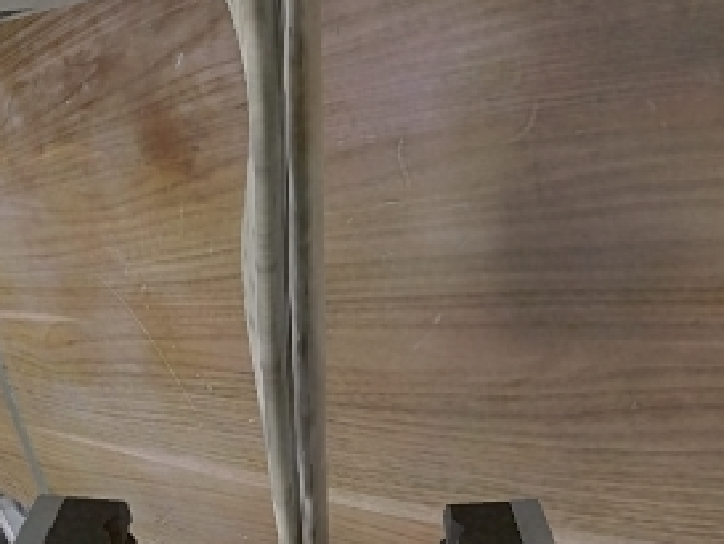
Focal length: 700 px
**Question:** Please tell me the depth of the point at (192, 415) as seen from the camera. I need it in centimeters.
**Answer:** 42.8 cm.

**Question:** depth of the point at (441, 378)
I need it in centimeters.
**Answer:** 31.8 cm.

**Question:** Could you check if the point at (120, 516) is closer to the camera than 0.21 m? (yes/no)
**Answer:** Yes.

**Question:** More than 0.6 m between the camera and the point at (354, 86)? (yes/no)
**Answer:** No.

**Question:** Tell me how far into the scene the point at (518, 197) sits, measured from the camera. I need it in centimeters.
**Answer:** 27.1 cm.

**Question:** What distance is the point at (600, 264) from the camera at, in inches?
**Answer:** 10.3 in.

